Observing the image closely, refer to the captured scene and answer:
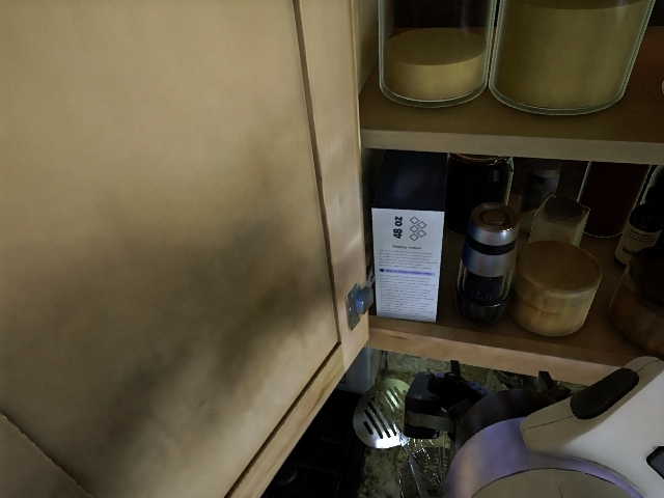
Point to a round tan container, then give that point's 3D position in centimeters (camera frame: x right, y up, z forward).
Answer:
(554, 282), at (23.4, -3.5, 50.2)

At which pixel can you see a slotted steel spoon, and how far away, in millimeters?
[359, 425], 755 millimeters

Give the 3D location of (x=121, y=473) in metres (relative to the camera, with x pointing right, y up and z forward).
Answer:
(-0.123, -0.132, 0.280)

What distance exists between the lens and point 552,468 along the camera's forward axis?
0.183 meters

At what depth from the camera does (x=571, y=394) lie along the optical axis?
351mm

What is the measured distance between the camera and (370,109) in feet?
1.490

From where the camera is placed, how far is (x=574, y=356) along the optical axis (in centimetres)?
51.0

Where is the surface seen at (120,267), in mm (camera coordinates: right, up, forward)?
(-104, -9, 234)

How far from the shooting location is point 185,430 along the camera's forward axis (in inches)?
12.60

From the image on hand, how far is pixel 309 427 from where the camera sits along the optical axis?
1.051 m

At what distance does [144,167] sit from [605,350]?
0.504 metres

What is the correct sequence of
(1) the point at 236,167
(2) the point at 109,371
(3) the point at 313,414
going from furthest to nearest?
(3) the point at 313,414 → (1) the point at 236,167 → (2) the point at 109,371

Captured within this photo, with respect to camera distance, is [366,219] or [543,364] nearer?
[543,364]

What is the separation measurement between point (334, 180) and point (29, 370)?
0.242 m

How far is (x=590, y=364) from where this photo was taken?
50.5cm

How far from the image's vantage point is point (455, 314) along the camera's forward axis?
1.876 ft

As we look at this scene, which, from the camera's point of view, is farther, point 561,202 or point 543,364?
point 561,202

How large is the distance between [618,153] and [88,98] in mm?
377

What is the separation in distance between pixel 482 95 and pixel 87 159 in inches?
14.49
